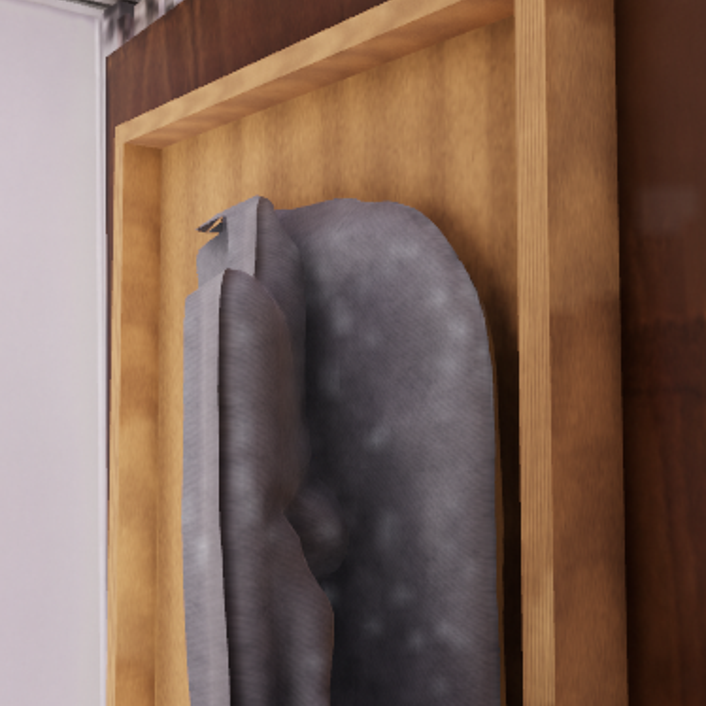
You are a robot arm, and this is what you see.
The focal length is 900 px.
Query: Estimate how far the point at column 412, row 644 lies from the wooden tray near column 550, row 17 in the physical scene. (Unit: inches) Tell me briefly.
Result: Estimated: 5.7 inches.
Query: I want to know how far the wooden tray near column 550, row 17 is from the camera. (Unit: inches) Tell me briefly.
Result: 7.6 inches.
Query: depth of the point at column 314, row 223
(Unit: inches) Tell me briefly.
Result: Somewhere near 9.9 inches.
Query: Find out if the point at column 437, row 503 is farther than 4 inches from the camera
Result: Yes.
Query: How far back from the lens is the point at column 412, row 644 (inches)? Tell me briefly.
Result: The depth is 8.6 inches.
Query: What's the depth of the point at column 438, row 382 in this frame (inches)? Tell me briefly.
Result: 8.5 inches.
Query: how far is the point at column 314, row 223 from the point at column 114, row 85 in real life
(Unit: inches) Tell me briefly.
Result: Best guess: 8.3 inches.
Query: What is the depth value of the point at column 593, row 699 (inches)? Tell me briefly.
Result: I'd estimate 7.8 inches.
